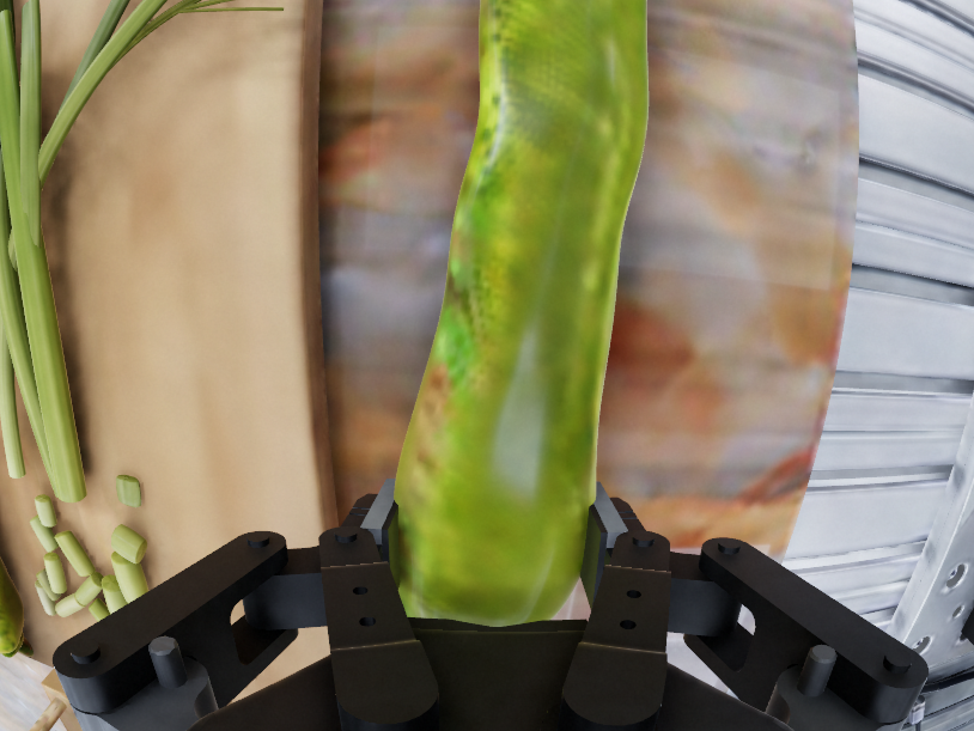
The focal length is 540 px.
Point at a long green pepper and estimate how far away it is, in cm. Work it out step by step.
Position in the image: (545, 165)
Opposite edges: (450, 246), (618, 270)
Apparent span = √((618 - 450)² + (270 - 246)²) = 170 px
Real span ≈ 3.9 cm
Distance from the camera = focal length × real span / apparent span = 540 × 3.9 / 170 = 12.4 cm
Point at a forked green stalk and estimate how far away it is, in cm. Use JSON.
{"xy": [99, 47], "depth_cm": 11.6}
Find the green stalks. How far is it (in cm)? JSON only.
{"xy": [11, 111], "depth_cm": 11.2}
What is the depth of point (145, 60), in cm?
13.0
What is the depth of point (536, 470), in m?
0.123
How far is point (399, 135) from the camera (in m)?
0.152
